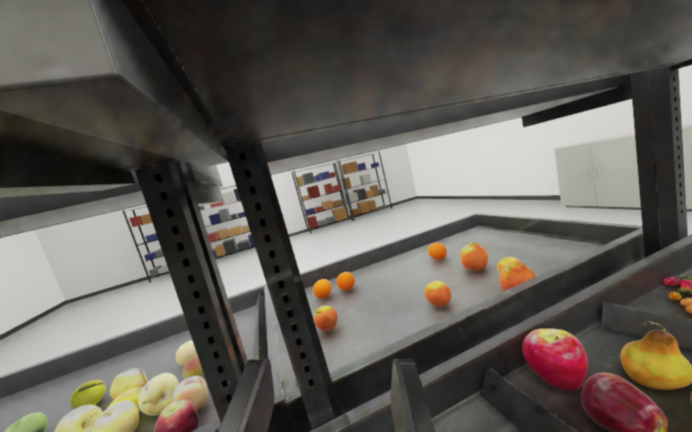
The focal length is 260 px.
**Question:** Forward distance along the gripper's axis, fingertips to pixel (90, 140)?
(A) 14.5 centimetres
(B) 29.7 centimetres
**Answer:** A

**Question:** Calculate the end-effector-frame translation, excluding approach, that aligns the gripper with pixel (74, 184).
(A) right: 23.4 centimetres, then down: 3.5 centimetres
(B) left: 23.4 centimetres, then up: 3.5 centimetres
(C) left: 23.4 centimetres, then down: 3.5 centimetres
(D) right: 23.4 centimetres, then up: 3.5 centimetres
**Answer:** B

**Question:** Would the gripper have to move left or right to meet pixel (90, 140)?
(A) left
(B) right
**Answer:** A

**Question:** How far in front of the tool tip does pixel (74, 184) sit along the gripper's pointing direction, ignoring sideways offset?
(A) 27.3 centimetres
(B) 15.8 centimetres
(C) 47.0 centimetres
**Answer:** B

